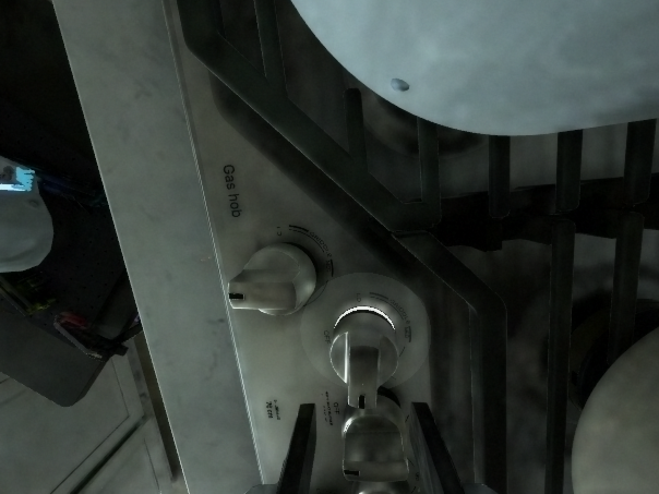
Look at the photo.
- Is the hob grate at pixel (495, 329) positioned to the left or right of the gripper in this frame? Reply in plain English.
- The hob grate at pixel (495, 329) lies to the gripper's right.
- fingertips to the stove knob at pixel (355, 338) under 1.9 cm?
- No
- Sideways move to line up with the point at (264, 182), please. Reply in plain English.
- I need to move sideways to line up with the point at (264, 182), and the move is 6.2 cm to the left.
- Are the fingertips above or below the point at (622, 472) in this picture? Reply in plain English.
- In the picture, the fingertips are above the point at (622, 472).
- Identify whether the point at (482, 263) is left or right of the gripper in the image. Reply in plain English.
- With respect to the fingers, the point at (482, 263) is located on the right.
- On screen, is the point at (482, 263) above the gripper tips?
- Yes.
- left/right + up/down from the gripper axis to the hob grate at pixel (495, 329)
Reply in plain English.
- The sideways and vertical offset from the gripper's axis to the hob grate at pixel (495, 329) is 7.4 cm to the right and 2.8 cm up.
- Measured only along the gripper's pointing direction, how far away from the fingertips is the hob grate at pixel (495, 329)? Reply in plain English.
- The remaining forward travel before the fingers are even with the hob grate at pixel (495, 329) is 2.4 cm.
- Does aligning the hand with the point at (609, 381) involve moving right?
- Yes
